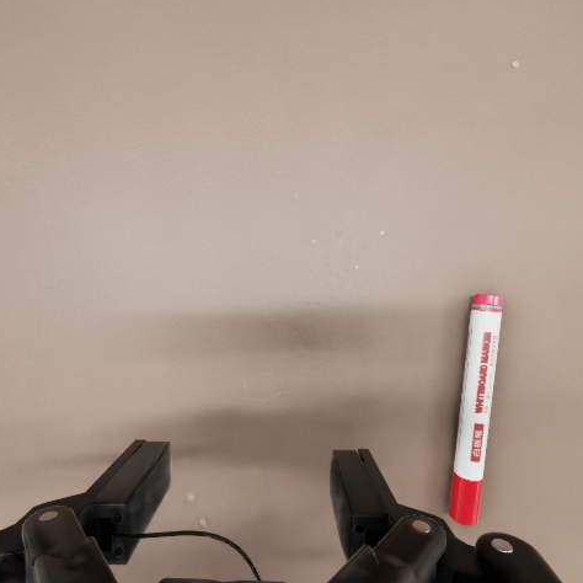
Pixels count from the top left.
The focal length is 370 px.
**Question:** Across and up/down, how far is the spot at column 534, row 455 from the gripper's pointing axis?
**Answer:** Go 17.8 cm right and 3.4 cm down.

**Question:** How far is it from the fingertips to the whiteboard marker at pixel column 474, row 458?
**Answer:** 14.4 cm, roughly.

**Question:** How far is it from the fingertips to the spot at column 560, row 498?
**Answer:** 21.9 cm, roughly.

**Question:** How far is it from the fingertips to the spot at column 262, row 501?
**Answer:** 9.6 cm, roughly.

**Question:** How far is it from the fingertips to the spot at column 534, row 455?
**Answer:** 19.5 cm, roughly.

